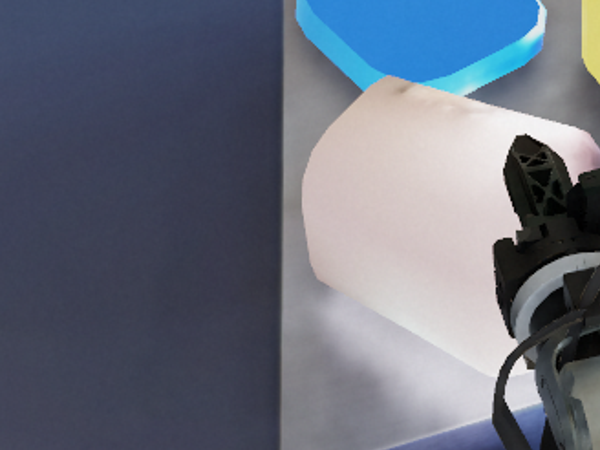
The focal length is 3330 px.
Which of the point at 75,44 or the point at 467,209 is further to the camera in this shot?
the point at 467,209

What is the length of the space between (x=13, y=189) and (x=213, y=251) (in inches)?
3.18

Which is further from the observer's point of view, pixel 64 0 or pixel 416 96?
pixel 416 96

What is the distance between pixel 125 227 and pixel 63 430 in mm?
95

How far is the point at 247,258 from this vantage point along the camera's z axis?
1.102 meters

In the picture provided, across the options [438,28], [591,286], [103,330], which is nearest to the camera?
[103,330]

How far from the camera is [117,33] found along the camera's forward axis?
1.012 metres

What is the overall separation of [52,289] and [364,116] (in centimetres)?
53.7

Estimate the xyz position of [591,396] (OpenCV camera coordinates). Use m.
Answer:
(0.124, 0.072, 1.410)

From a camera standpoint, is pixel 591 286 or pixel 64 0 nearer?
pixel 64 0

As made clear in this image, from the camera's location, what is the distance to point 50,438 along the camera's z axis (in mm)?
1134

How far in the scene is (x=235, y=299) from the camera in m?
1.114

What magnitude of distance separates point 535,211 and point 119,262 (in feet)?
1.485

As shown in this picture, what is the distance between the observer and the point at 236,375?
1.142 metres

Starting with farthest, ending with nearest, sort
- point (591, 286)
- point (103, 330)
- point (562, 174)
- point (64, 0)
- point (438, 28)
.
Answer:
point (438, 28), point (562, 174), point (591, 286), point (103, 330), point (64, 0)

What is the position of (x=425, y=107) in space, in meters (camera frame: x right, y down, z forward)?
(0.060, -0.057, 1.601)

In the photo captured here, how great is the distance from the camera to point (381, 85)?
1.621 meters

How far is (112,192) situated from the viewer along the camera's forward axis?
3.477 ft

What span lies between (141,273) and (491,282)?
0.473 metres

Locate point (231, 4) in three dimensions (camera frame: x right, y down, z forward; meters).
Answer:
(-0.021, -0.067, 1.018)

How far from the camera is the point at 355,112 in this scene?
5.269ft

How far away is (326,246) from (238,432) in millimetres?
450

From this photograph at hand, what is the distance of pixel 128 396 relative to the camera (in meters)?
1.132
